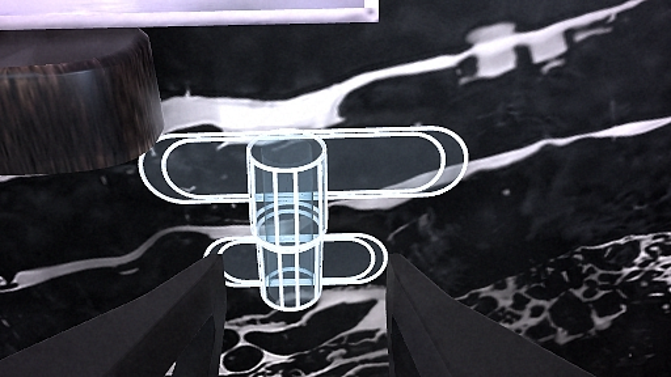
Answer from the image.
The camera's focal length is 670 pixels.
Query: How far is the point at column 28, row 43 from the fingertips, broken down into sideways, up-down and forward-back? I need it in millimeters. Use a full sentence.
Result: In the tool frame, the point at column 28, row 43 is offset from the fingertips by 57 millimetres left, 49 millimetres up and 14 millimetres forward.
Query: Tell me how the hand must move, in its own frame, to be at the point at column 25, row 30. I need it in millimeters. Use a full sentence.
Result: It's 62 millimetres left, 49 millimetres up and 24 millimetres forward in the gripper's frame.
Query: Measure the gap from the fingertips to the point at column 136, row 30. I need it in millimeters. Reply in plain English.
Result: Distance from the fingertips to the point at column 136, row 30: 65 millimetres.
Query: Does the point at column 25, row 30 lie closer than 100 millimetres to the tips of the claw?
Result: yes
